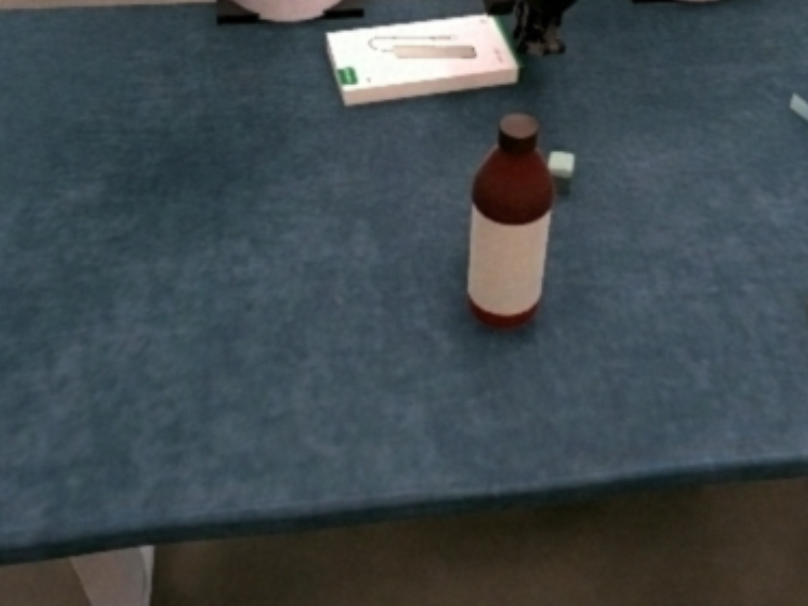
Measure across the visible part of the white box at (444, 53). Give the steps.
True size ~ 20.3 cm
Edges: (333, 69), (512, 45)
Size in pixels = sqrt((512 - 333)**2 + (69 - 45)**2) = 181 px
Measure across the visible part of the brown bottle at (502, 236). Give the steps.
True size ~ 6.2 cm
Edges: (470, 236), (547, 238)
Size in pixels = sqrt((547 - 470)**2 + (238 - 236)**2) = 77 px
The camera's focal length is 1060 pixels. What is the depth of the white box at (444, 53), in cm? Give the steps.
Depth = focal length * true size / size in pixels = 1060 * 20.3 / 181 = 118.9 cm
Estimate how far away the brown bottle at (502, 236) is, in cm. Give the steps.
Depth = focal length * true size / size in pixels = 1060 * 6.2 / 77 = 85.4 cm
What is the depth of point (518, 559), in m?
1.582
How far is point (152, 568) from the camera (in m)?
1.551
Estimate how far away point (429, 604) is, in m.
1.526
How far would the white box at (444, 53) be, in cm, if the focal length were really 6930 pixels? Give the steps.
Depth = focal length * true size / size in pixels = 6930 * 20.3 / 181 = 777.2 cm
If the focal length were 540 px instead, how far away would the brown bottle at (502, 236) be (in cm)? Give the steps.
Depth = focal length * true size / size in pixels = 540 * 6.2 / 77 = 43.5 cm
